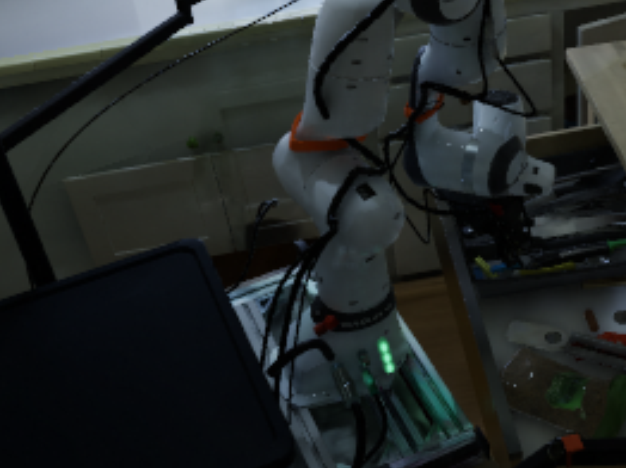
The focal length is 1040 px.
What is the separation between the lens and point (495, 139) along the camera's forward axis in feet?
5.217

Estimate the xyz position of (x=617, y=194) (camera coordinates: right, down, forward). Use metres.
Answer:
(0.588, -0.076, 1.960)

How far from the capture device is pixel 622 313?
1.752 metres

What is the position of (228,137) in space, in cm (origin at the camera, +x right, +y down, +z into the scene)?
(-20.7, -24.1, 259.6)

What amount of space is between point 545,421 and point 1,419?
2.620 ft

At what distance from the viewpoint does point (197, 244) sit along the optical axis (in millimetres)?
1731

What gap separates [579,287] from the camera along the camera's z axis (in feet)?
5.974

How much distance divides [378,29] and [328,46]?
0.221 ft

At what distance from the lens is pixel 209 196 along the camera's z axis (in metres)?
2.694

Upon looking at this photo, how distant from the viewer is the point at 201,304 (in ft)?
5.343

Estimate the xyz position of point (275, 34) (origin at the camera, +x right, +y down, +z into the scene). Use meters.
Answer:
(-0.084, -0.464, 2.416)

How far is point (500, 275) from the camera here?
1859 mm

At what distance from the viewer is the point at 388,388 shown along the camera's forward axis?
5.300ft

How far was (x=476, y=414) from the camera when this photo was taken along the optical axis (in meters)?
2.545
